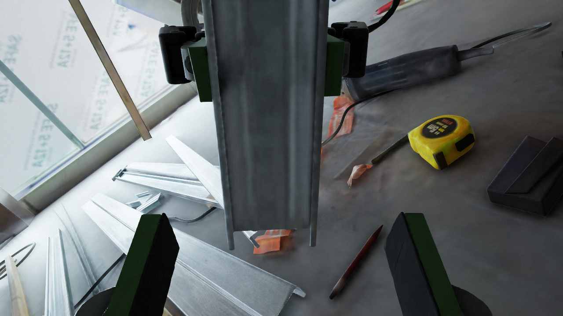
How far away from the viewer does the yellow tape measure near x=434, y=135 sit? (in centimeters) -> 40.3 centimeters
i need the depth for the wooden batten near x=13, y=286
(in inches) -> 36.9 inches
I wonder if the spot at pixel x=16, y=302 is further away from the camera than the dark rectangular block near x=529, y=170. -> yes
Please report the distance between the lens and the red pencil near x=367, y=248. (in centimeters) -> 35.3 centimeters
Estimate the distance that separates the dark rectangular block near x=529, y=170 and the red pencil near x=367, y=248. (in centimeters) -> 17.3 centimeters
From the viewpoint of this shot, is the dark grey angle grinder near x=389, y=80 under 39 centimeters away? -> no
